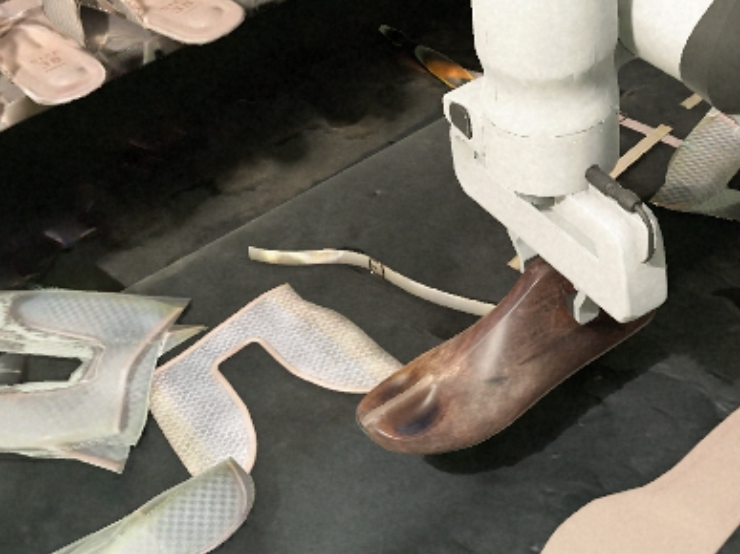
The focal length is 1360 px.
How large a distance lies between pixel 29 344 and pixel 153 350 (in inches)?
4.56

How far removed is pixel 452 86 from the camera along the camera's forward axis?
1.401 m

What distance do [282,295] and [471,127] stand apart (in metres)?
0.331

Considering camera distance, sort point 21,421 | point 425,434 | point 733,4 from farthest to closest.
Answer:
point 21,421, point 425,434, point 733,4

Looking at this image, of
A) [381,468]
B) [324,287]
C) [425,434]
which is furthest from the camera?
[324,287]

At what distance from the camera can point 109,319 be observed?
1.185 m

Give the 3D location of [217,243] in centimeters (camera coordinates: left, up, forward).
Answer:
(14.1, 3.1, 125.7)

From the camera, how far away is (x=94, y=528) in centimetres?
101.0

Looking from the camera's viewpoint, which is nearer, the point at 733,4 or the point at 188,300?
the point at 733,4

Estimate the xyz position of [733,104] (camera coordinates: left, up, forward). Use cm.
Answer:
(-21.4, 10.2, 79.9)

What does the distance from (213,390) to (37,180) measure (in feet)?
1.289

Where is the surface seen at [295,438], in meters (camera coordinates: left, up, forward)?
(0.058, -0.126, 1.053)

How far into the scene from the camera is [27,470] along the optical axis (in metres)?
1.065

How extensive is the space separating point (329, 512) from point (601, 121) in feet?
1.156

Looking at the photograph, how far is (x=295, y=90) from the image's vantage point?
144.6 cm

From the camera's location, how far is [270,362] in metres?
1.124

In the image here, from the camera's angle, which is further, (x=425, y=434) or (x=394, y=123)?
(x=394, y=123)

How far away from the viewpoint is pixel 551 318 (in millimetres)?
953

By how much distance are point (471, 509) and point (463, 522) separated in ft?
0.044

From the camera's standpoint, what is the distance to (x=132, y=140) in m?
1.413

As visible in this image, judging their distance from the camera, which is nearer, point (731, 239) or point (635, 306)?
point (635, 306)

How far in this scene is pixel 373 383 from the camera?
3.562ft

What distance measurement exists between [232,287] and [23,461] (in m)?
0.242
